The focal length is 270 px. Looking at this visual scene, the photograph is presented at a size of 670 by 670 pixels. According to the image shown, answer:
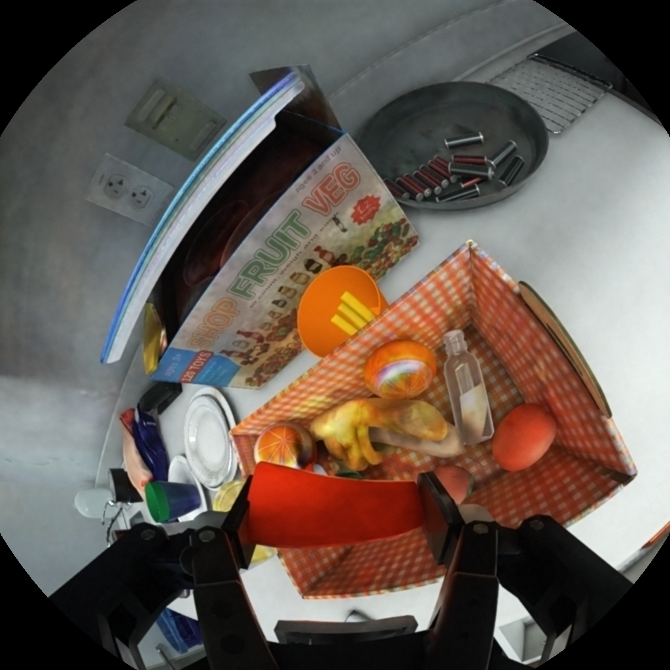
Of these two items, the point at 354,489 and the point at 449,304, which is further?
the point at 449,304

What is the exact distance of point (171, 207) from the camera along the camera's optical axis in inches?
4.96

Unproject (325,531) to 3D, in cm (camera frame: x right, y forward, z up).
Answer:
(-0.3, 7.7, -6.9)

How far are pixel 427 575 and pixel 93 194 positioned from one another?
19.90 inches

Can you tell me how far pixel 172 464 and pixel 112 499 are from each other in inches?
24.52

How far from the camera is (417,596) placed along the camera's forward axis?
7.12 inches

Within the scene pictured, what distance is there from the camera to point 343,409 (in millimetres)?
212

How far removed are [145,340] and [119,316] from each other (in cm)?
8.3

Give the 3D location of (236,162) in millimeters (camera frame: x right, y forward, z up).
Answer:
(-58, 128, 101)

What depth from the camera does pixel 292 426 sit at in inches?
8.93

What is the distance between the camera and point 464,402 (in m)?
0.186

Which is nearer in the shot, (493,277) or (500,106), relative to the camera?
(493,277)

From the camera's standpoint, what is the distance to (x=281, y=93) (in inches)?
4.01

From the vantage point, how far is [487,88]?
209 mm

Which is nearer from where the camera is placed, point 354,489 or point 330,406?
point 354,489

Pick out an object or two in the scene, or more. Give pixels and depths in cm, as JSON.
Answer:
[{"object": "toy banana", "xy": [352, 425], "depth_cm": 20.6}, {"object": "toy food cardboard box", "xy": [222, 245], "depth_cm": 24.5}, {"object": "toy orange", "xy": [388, 372], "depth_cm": 17.6}]

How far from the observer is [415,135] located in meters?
0.293

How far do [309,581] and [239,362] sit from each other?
23.7 centimetres
